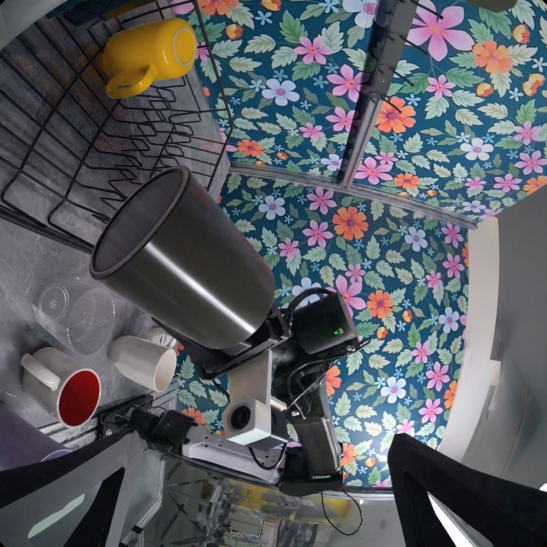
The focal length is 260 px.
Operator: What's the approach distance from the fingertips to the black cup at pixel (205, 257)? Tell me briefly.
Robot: 6.6 centimetres more.
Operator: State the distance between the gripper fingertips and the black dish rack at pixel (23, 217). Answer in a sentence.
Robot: The gap is 25.5 centimetres.
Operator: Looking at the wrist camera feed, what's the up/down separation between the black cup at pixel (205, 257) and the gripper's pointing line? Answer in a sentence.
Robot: I'd say 6.0 centimetres up.
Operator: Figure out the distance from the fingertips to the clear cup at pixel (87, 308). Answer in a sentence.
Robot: The gap is 32.1 centimetres.
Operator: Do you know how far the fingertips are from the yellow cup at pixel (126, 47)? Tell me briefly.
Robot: About 37.0 centimetres straight-line.
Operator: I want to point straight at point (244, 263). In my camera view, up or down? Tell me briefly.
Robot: Up, toward point (244, 263).
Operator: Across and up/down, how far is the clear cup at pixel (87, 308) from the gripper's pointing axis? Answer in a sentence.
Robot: Aligning the claw with the clear cup at pixel (87, 308) in gripper coordinates takes 24.1 centimetres left and 2.4 centimetres down.
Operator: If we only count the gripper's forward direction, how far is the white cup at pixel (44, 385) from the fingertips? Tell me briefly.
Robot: Close to 11.4 centimetres.
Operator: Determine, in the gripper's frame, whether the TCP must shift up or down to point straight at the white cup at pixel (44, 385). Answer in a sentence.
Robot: To aim directly at the white cup at pixel (44, 385), the end effector must shift, in its own frame, down.
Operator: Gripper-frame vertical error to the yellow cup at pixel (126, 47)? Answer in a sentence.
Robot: For the arm to point straight at the yellow cup at pixel (126, 47), its up/down shift in the tool frame is 28.9 centimetres up.
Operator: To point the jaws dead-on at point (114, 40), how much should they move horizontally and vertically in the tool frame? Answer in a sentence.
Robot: Move the gripper 18.3 centimetres left and 31.1 centimetres up.
